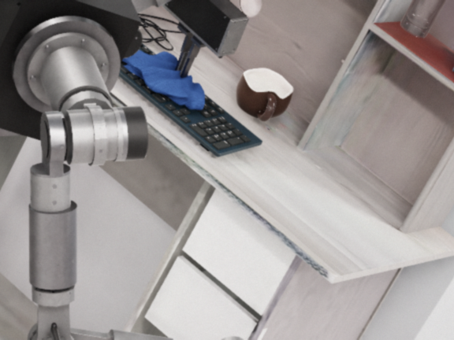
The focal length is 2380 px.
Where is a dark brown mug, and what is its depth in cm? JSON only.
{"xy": [251, 92], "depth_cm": 436.4}
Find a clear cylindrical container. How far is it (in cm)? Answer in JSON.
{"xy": [422, 22], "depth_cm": 428.1}
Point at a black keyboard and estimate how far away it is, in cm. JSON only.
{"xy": [223, 136], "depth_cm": 418.6}
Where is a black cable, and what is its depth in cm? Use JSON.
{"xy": [155, 27], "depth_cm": 451.1}
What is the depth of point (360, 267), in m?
4.035
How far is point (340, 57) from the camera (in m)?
4.458
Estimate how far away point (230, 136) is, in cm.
419.9
